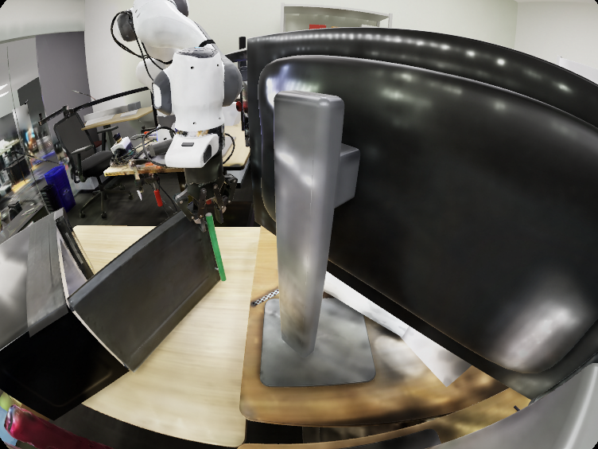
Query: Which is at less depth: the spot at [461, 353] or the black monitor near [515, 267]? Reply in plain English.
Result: Of the black monitor near [515, 267] and the spot at [461, 353], the one nearer the lens is the black monitor near [515, 267].
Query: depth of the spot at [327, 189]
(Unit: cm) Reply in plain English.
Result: From the look of it, the spot at [327, 189] is 22.6 cm from the camera.
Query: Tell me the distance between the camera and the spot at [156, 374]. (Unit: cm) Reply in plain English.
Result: Relative to the camera, the spot at [156, 374] sits at a depth of 43.5 cm.
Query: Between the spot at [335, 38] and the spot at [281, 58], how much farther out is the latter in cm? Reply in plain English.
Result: The camera's distance to the spot at [281, 58] is greater than its distance to the spot at [335, 38] by 5.9 cm.
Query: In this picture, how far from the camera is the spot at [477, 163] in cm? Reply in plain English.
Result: In this image, the depth of the spot at [477, 163] is roughly 16.8 cm.
